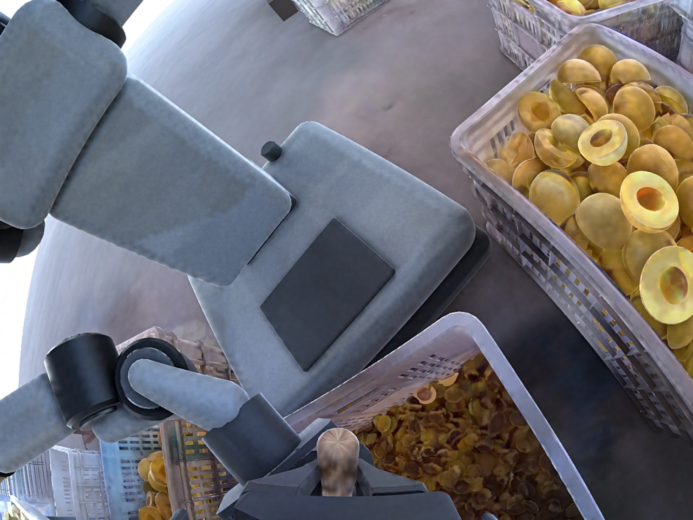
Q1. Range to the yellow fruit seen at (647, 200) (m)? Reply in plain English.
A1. The distance from the camera to the yellow fruit seen at (647, 200) is 0.249 metres.

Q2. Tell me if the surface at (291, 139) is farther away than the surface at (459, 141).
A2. Yep

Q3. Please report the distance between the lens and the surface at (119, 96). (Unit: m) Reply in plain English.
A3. The surface at (119, 96) is at a depth of 0.237 metres.

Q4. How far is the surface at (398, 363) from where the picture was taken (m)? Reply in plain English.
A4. The surface at (398, 363) lies at roughly 0.337 metres from the camera.

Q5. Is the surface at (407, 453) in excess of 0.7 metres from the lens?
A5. Nope

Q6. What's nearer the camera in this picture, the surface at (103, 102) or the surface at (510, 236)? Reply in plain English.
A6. Of the two, the surface at (103, 102) and the surface at (510, 236), the one nearest the camera is the surface at (103, 102).

